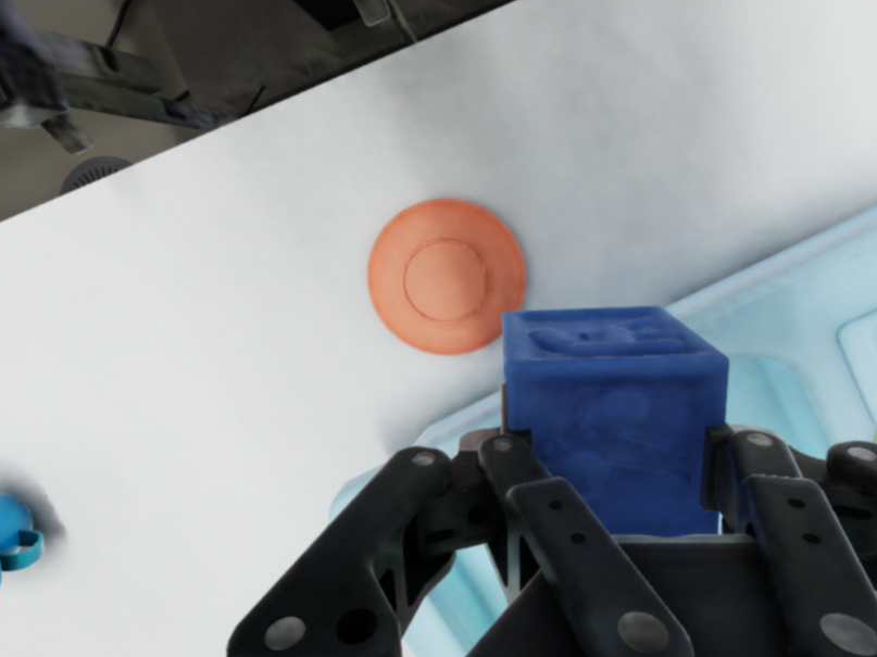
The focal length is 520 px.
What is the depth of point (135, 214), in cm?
32.4
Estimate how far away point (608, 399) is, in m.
0.128
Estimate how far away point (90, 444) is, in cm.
36.6
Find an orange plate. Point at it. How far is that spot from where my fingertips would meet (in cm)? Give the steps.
Where the fingertips would meet: at (592, 406), depth ≈ 16.6 cm
Orange plate: at (448, 293), depth ≈ 31.1 cm
Ahead = object depth - fingertip depth = 31.1 - 16.6 = 14.5 cm
Right of the fingertips ≈ -4.9 cm
Down from the fingertips ≈ -3.8 cm
Distance = √(ahead² + right² + down²) = √(14.5² + (-4.9)² + (-3.8)²) = 15.8 cm
